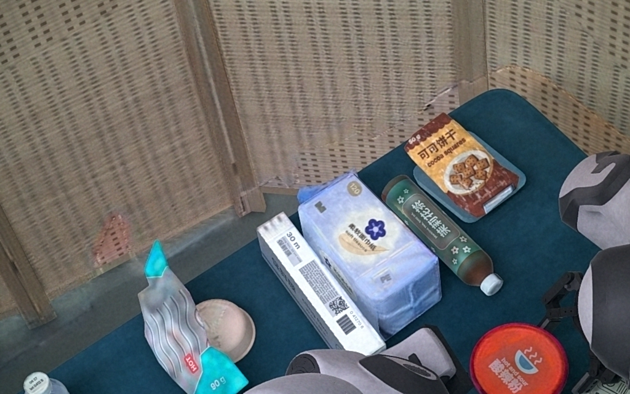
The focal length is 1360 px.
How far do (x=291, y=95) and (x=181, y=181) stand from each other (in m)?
0.321

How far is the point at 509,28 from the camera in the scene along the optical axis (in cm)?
229.9

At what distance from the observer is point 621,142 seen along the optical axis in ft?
7.728

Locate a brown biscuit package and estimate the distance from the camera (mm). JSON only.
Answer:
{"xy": [492, 182], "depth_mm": 1950}

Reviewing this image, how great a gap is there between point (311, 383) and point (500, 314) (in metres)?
0.746

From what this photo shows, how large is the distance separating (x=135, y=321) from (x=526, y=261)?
560mm

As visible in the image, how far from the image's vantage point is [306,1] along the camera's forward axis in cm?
236.7

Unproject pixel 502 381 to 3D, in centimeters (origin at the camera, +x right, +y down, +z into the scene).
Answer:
(23.2, 22.9, 168.9)

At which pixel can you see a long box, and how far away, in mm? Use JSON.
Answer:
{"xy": [284, 257], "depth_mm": 1884}

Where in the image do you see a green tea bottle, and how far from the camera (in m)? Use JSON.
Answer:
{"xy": [415, 205], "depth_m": 1.939}

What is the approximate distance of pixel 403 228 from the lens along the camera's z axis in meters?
1.861

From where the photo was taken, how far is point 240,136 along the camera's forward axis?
8.924ft

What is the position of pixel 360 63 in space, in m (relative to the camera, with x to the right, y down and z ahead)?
(0.084, -0.243, 2.483)

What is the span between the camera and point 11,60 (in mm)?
2284

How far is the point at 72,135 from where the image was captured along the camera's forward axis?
2491 millimetres

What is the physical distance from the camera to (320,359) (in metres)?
1.455

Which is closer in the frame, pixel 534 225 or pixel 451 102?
pixel 534 225

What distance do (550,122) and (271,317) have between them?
0.523 metres

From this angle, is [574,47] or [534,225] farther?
[574,47]

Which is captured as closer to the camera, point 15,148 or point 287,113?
point 15,148
